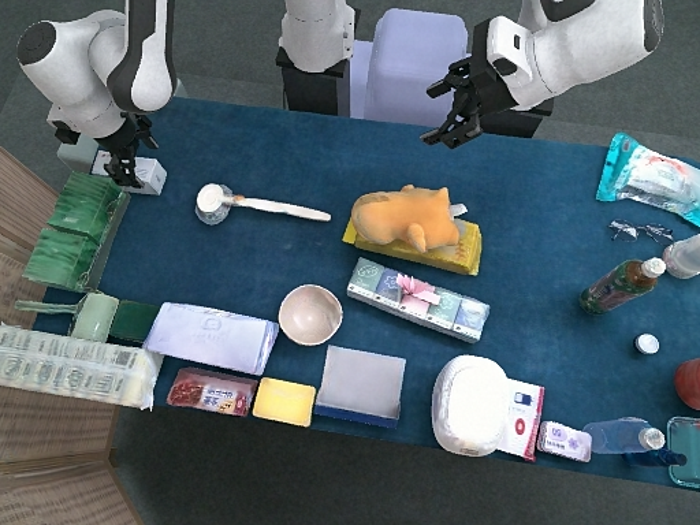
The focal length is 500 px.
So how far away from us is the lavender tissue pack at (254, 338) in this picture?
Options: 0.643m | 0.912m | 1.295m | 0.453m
0.912m
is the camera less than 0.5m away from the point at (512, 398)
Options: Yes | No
No
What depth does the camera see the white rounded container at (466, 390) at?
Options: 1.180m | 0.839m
0.839m
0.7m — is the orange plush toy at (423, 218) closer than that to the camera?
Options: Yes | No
No
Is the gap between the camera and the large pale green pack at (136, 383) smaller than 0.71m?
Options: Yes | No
No
